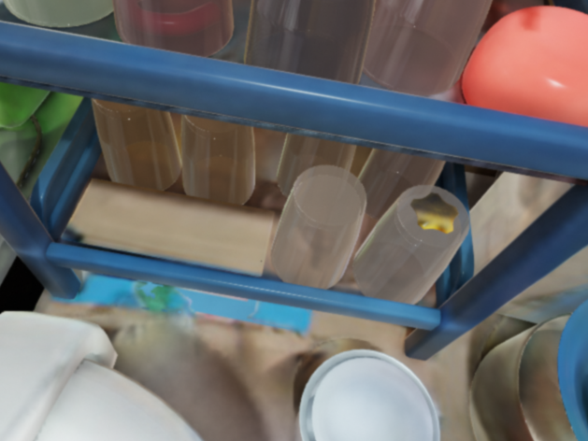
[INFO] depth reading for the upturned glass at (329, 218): 30 cm
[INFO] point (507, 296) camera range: 30 cm
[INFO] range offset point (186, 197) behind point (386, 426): 7 cm
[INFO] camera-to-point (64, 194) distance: 38 cm
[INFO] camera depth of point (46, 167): 35 cm
